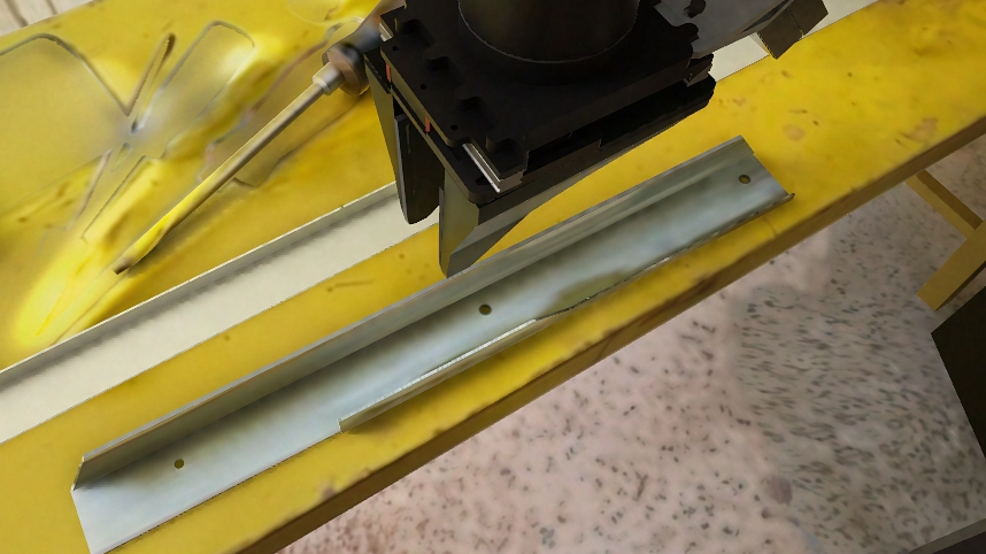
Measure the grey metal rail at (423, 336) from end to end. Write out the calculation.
Real size ≈ 37.5 cm
Edge pixels: (77, 513), (761, 164)
Size in the image = √((761 - 77)² + (513 - 164)²) = 768 px
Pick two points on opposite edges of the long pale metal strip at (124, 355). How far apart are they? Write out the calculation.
Real size ≈ 3.1 cm
Edge pixels: (106, 319), (135, 376)
Size in the image = √((135 - 106)² + (376 - 319)²) = 64 px
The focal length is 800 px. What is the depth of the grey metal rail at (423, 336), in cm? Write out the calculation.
Depth = focal length × real size / size in the image = 800 × 37.5 / 768 = 39.1 cm
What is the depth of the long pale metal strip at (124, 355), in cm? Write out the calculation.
Depth = focal length × real size / size in the image = 800 × 3.1 / 64 = 38.8 cm
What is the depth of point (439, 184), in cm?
33.9
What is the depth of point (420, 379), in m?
0.357
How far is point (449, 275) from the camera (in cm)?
33.4
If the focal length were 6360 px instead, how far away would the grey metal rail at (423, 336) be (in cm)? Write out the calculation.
Depth = focal length × real size / size in the image = 6360 × 37.5 / 768 = 310.5 cm
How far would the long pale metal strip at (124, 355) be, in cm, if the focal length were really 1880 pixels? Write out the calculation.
Depth = focal length × real size / size in the image = 1880 × 3.1 / 64 = 91.1 cm
